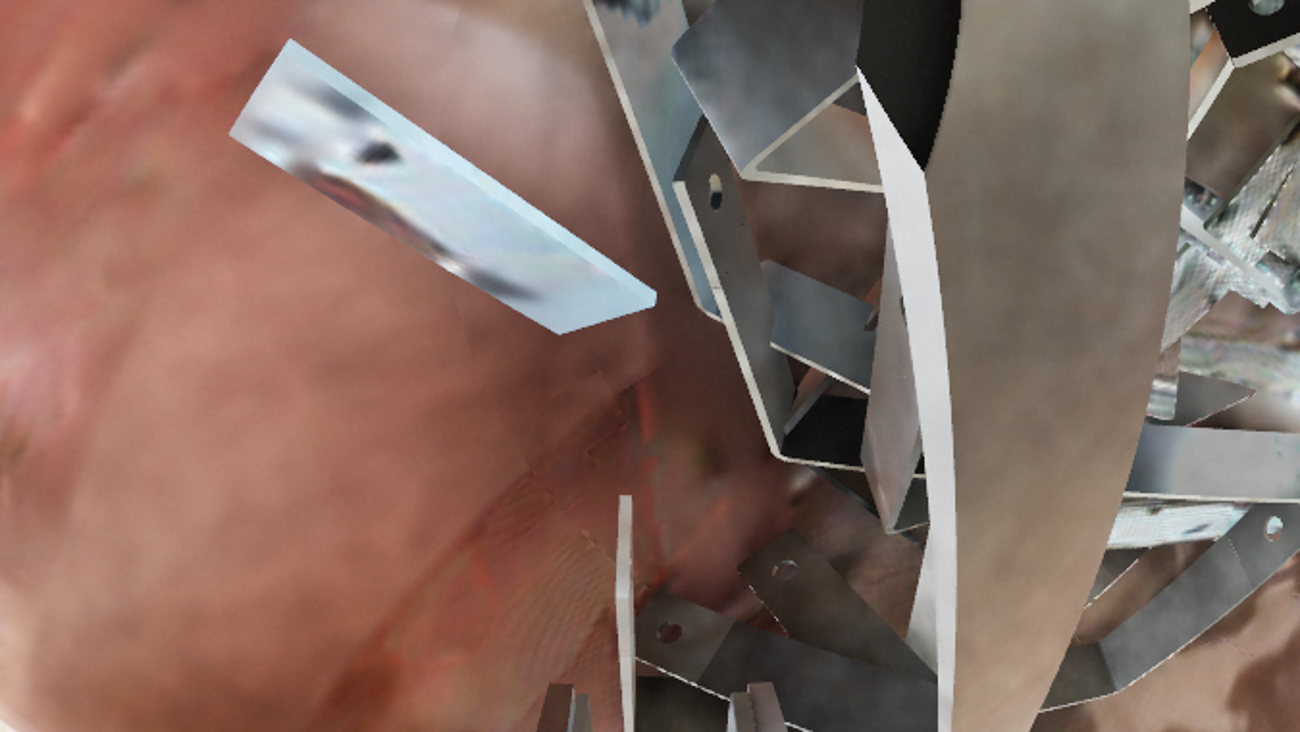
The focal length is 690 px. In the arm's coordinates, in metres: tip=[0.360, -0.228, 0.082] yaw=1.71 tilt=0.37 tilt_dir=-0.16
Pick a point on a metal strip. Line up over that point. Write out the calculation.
Metal strip: pixel (1222, 580)
Going straight down, the gripper lands at: (689, 466)
Offset right in the image ≈ 0.136 m
Offset up in the image ≈ -0.008 m
Image right, in the arm's axes = (cos(yaw), sin(yaw)) = (cos(1.71), sin(1.71)) = (-0.139, 0.990)
Image up, in the arm's axes = (-sin(yaw), cos(yaw)) = (-0.990, -0.139)
Move = offset right × image right + offset up × image up = 0.136 × (-0.139, 0.990) + (-0.008) × (-0.990, -0.139) = (-0.011, 0.136) m
Goal = tip + move = (0.360, -0.228) + (-0.011, 0.136) = (0.349, -0.092) m
Distance to move = √((-0.011)² + 0.136²) = 0.136 m
Already lined up (within 0.02 m)? 0.136 ≥ 0.02, so no
